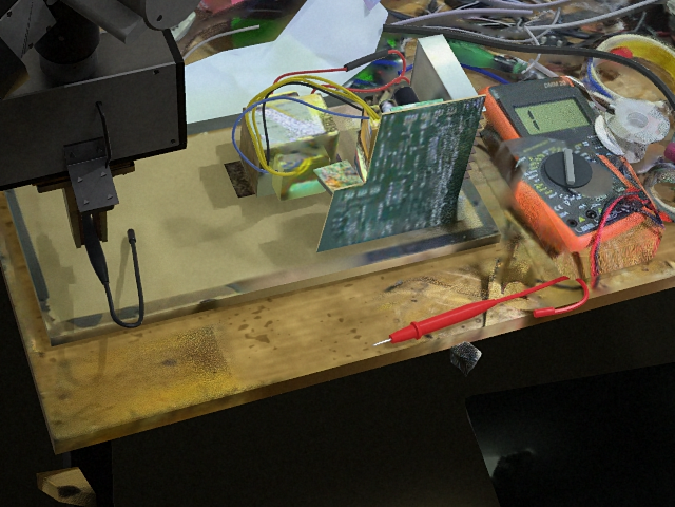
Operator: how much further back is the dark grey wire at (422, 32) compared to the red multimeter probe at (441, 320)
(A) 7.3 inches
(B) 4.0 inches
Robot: (A)
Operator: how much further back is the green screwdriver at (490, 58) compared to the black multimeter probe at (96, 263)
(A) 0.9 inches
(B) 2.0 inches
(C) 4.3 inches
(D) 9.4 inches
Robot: (D)
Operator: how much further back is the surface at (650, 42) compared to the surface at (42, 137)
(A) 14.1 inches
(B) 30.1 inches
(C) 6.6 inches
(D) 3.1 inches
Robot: (A)
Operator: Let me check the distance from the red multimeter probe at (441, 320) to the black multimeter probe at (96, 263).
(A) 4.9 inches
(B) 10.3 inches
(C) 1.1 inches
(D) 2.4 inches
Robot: (B)
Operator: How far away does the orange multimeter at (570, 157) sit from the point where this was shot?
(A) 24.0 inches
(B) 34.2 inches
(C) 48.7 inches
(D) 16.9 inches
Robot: (C)
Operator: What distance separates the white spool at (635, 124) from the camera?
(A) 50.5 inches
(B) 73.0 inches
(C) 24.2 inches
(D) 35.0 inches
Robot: (A)
